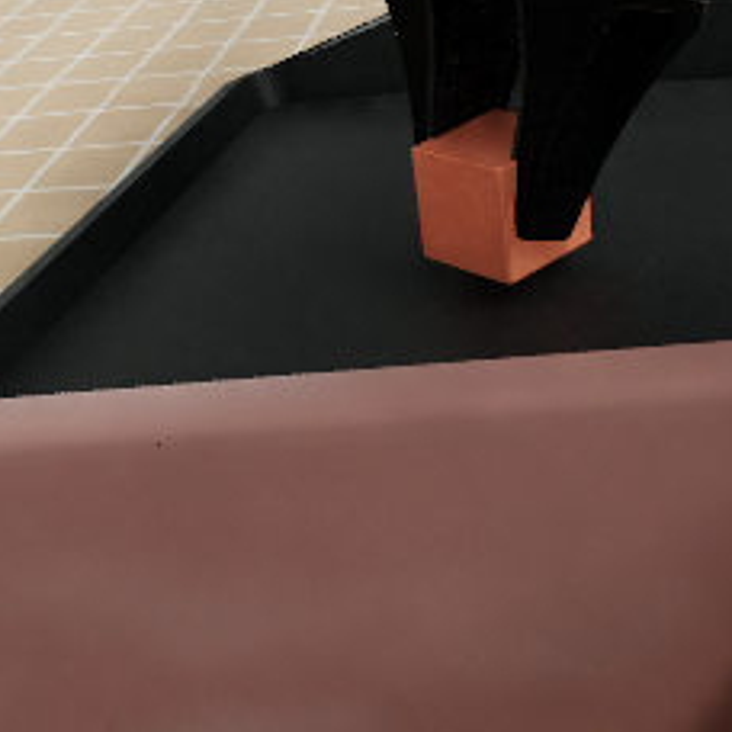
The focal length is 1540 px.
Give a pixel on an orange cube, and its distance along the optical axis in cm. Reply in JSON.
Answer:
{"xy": [463, 239], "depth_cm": 43.9}

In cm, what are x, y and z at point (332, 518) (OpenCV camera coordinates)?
(-0.5, 2.1, 21.4)

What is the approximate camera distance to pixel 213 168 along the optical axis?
57.7 centimetres

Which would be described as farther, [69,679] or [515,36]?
[515,36]

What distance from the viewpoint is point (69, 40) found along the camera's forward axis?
31.27 inches

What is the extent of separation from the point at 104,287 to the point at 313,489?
28.8cm

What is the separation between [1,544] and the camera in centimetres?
21.8

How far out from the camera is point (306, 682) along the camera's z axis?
0.221 m

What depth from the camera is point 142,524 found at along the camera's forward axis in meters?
0.216

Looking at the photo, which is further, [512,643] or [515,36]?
[515,36]

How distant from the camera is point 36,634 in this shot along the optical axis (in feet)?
0.728

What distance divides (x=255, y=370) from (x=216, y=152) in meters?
0.192

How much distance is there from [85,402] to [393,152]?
355 millimetres

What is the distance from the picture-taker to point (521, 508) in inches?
8.32

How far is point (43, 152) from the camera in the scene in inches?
24.83

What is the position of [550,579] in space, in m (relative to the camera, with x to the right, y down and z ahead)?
(0.025, 0.029, 0.214)
